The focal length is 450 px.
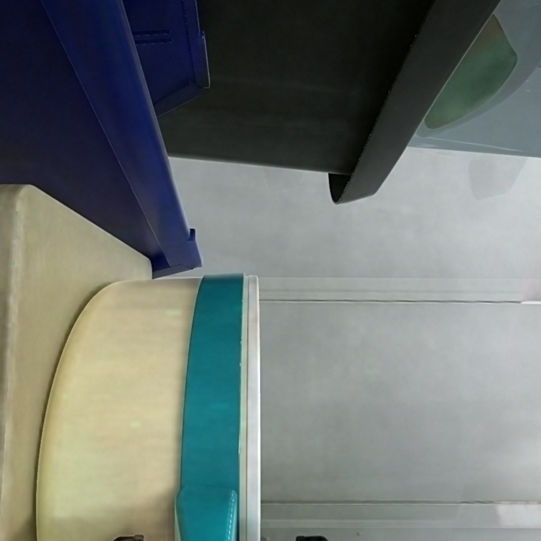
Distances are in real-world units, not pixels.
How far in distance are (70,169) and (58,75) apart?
52 millimetres

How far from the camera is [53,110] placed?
13.6 cm

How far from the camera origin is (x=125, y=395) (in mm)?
118

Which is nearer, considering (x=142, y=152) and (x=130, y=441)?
(x=130, y=441)

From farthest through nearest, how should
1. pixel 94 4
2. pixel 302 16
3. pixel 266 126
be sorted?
pixel 266 126, pixel 302 16, pixel 94 4

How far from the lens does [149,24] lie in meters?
0.25

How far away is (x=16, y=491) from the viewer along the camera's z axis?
4.15 inches

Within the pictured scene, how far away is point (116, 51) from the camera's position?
10.8cm

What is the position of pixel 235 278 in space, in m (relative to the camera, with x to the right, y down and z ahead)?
(-0.012, 0.003, 0.156)

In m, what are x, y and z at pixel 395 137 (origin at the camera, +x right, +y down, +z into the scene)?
(0.099, -0.106, 0.362)

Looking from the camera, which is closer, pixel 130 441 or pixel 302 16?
pixel 130 441

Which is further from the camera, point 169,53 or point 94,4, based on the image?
point 169,53

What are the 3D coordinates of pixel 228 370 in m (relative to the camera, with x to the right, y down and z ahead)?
(-0.012, 0.027, 0.121)

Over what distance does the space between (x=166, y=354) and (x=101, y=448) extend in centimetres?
2.9

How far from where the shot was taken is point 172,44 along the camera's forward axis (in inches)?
10.28

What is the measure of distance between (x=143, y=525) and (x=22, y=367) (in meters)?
0.05

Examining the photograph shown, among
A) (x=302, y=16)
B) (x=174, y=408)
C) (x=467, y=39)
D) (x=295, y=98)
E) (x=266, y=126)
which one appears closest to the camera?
(x=174, y=408)

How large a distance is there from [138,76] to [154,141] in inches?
1.05

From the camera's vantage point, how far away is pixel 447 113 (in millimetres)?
437

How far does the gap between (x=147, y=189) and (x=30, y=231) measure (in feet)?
0.20

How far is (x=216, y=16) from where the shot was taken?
290 mm

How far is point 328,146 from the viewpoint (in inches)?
16.75

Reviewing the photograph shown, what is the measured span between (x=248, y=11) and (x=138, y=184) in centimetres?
18.0
